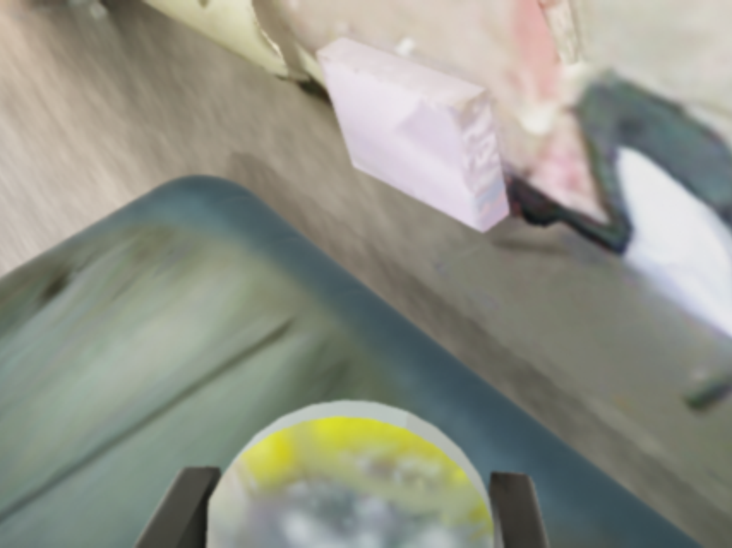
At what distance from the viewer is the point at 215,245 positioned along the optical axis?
51.4cm

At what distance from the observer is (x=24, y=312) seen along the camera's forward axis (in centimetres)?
48.9

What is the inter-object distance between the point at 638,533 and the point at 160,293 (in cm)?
25.7

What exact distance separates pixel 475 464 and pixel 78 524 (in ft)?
0.557

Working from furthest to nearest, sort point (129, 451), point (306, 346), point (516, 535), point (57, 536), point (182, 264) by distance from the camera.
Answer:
point (182, 264)
point (306, 346)
point (129, 451)
point (57, 536)
point (516, 535)

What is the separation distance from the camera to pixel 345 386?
0.448 m

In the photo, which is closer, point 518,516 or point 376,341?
point 518,516

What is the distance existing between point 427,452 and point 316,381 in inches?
12.05

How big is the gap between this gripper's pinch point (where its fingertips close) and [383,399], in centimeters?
27.8

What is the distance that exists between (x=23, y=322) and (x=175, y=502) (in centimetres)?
36.8

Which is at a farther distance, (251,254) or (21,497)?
(251,254)

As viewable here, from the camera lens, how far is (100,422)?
44.1 cm

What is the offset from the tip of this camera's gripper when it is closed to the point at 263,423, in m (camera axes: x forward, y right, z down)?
(0.272, -0.045, 0.026)

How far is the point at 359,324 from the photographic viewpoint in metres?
0.474

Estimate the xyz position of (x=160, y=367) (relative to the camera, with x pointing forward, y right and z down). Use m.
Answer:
(0.461, -0.098, 0.044)

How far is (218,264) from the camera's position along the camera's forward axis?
505 mm

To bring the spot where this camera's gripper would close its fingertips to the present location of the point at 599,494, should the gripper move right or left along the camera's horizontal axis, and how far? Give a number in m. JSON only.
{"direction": "right", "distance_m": 0.101}

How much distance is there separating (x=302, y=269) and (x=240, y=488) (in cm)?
35.5

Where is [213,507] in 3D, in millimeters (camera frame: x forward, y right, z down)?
(151, -24, 37)

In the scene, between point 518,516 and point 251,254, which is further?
point 251,254

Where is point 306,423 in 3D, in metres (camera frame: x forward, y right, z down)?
(0.149, -0.009, 0.023)

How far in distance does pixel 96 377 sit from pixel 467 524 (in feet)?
1.127

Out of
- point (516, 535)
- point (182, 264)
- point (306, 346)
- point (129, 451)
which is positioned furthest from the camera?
point (182, 264)

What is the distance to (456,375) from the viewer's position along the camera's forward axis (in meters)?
0.456

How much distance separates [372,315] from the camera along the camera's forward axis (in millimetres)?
481

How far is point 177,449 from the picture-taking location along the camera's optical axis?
0.429m

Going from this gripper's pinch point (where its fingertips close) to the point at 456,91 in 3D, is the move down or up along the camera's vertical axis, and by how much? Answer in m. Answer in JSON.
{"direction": "up", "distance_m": 0.112}
